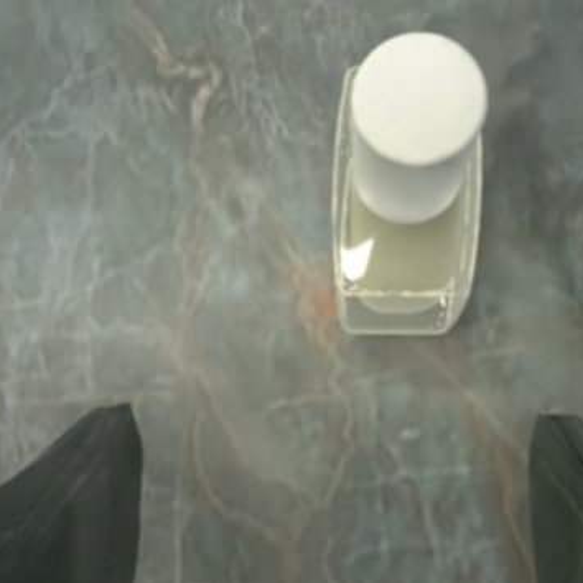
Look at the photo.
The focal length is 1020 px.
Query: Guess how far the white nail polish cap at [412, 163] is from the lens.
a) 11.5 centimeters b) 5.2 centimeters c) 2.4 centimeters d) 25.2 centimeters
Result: a) 11.5 centimeters
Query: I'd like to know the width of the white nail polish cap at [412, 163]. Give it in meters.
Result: 0.014 meters
